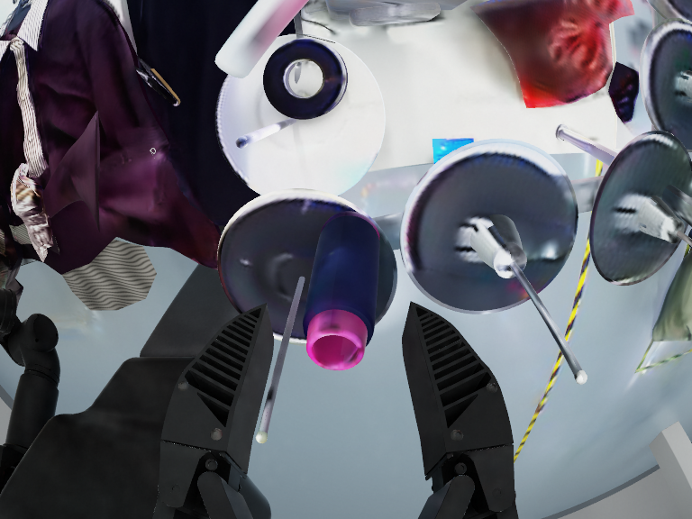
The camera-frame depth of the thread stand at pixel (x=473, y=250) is 21 centimetres.
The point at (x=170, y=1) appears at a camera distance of 31 centimetres.
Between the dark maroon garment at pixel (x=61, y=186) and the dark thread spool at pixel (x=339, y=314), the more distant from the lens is the dark maroon garment.
